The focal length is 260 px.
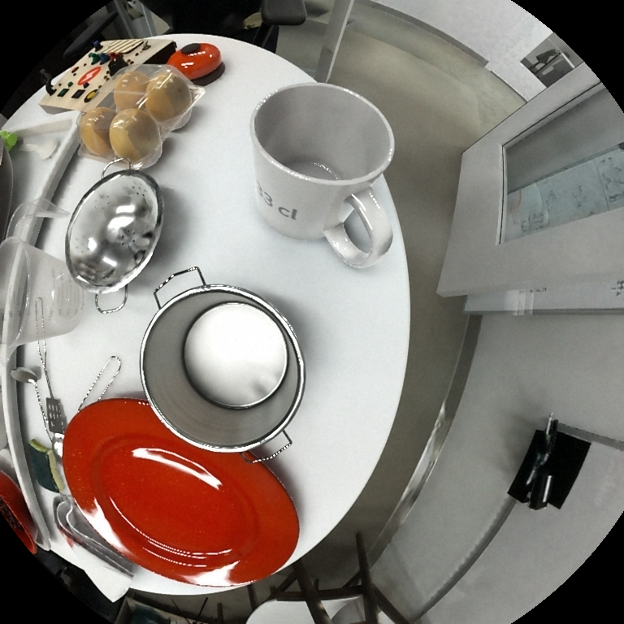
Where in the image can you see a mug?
[322, 127]

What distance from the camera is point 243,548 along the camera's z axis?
0.180 meters

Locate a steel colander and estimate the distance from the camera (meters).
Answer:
[145,220], 0.175 meters

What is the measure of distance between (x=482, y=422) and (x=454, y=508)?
369mm

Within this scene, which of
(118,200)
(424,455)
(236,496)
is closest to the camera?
(118,200)

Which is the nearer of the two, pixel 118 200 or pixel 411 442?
pixel 118 200

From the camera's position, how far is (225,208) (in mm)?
195

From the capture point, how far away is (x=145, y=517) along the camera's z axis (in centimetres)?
16.9

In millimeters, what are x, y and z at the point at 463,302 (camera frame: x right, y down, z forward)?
(715, -44, 1057)

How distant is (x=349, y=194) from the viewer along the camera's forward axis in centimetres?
12.6

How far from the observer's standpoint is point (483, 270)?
754mm

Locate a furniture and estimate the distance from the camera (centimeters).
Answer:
(313, 595), 48.1 centimeters

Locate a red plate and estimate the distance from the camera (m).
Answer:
(161, 523), 0.171 m

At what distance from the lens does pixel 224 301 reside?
191 mm

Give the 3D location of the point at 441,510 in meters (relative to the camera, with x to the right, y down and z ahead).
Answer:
(0.540, 0.827, 0.736)

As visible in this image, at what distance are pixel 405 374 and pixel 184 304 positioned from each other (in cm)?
101.9

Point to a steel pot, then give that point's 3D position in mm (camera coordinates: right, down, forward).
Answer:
(204, 390), at (-87, 64, 188)

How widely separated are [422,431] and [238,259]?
3.805 ft

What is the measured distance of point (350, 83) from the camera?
1003mm

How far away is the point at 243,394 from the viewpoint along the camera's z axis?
0.632 feet

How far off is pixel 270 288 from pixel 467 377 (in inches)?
42.08
